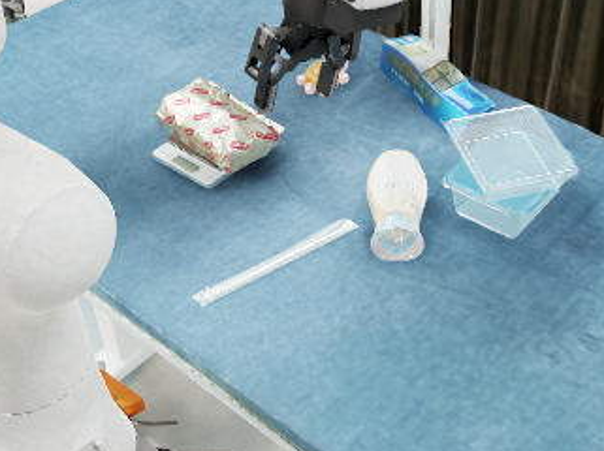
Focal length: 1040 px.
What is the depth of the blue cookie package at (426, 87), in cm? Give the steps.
Real span: about 6.9 cm
Endpoints: (414, 101), (449, 64)
Span in pixels = sqrt((449 - 414)^2 + (101 - 64)^2) = 51 px
Depth = focal length * real span / span in pixels = 1040 * 6.9 / 51 = 140.7 cm
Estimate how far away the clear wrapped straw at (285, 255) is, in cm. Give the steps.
Real span: about 20.6 cm
Endpoints: (196, 300), (353, 222)
Span in pixels = sqrt((353 - 196)^2 + (300 - 222)^2) = 175 px
Depth = focal length * real span / span in pixels = 1040 * 20.6 / 175 = 122.4 cm
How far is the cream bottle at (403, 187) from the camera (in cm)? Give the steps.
Real span: about 7.1 cm
Endpoints: (366, 187), (426, 187)
Span in pixels = 426 - 366 = 60 px
Depth = focal length * real span / span in pixels = 1040 * 7.1 / 60 = 123.1 cm
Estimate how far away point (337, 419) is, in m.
1.029
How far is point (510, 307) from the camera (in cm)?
114.4
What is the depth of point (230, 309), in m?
1.136
